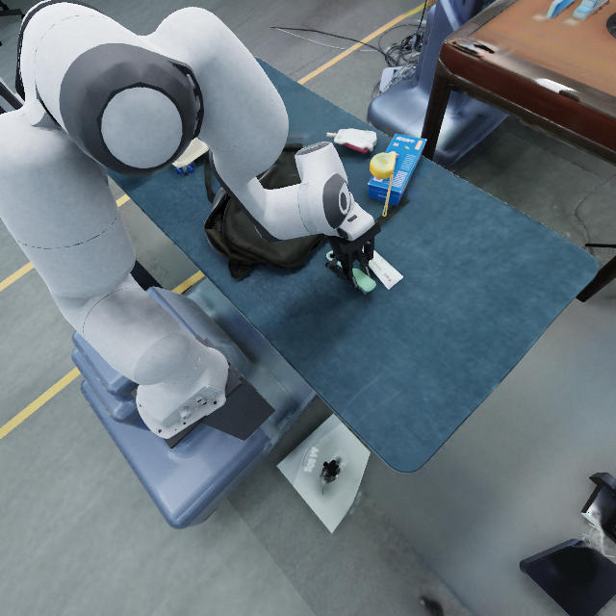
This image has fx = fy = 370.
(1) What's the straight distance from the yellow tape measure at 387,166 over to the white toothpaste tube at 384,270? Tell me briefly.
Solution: Around 0.29 meters, point to point.
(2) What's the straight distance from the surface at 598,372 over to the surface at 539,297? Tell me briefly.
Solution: Around 0.93 meters, point to point.
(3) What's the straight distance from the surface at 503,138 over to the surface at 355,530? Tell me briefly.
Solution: Around 2.15 meters, point to point.
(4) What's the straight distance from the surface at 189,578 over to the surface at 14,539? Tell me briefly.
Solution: Around 0.74 meters, point to point.
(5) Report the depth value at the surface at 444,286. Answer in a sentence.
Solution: Its depth is about 0.90 meters.
